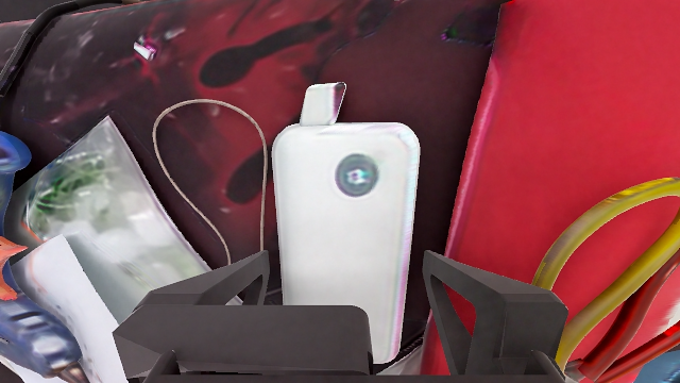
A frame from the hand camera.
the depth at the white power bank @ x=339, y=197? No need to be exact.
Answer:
About 0.15 m
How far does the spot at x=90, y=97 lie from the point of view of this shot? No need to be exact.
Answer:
About 0.16 m
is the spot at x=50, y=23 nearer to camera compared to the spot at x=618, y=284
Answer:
No
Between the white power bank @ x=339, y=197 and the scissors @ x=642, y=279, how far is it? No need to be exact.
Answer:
About 0.13 m
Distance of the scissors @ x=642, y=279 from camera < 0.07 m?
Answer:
No
